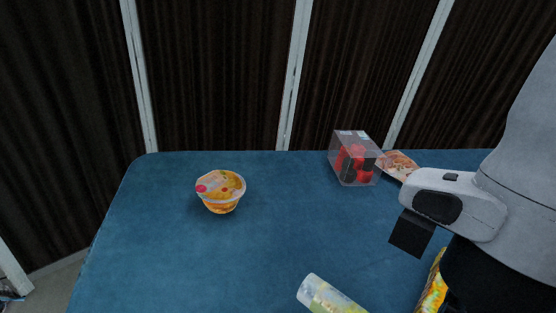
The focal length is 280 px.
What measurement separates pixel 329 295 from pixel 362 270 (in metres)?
0.17

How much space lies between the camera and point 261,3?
88.8cm

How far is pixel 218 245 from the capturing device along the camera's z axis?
46.5 cm

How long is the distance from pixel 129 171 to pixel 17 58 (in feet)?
1.58

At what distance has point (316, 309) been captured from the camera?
314 mm

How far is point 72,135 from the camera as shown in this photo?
90.1 cm

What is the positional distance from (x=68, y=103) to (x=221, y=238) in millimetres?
721

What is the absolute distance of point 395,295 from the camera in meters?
0.43

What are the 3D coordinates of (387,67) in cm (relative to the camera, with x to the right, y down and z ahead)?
(45.3, -36.9, 115.0)

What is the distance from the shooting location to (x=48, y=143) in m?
0.87

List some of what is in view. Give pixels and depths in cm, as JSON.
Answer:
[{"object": "clear box", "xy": [353, 148], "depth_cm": 60.7}, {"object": "orange jelly cup", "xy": [229, 184], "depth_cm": 52.0}]

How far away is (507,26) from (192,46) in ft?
3.69

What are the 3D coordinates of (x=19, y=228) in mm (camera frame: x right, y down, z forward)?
(-869, 242, 936)

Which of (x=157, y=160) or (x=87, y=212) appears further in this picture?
(x=87, y=212)

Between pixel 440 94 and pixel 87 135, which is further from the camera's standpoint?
pixel 440 94

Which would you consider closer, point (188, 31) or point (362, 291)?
point (362, 291)

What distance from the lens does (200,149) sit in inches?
46.13

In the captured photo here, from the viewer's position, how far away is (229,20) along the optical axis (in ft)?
2.96
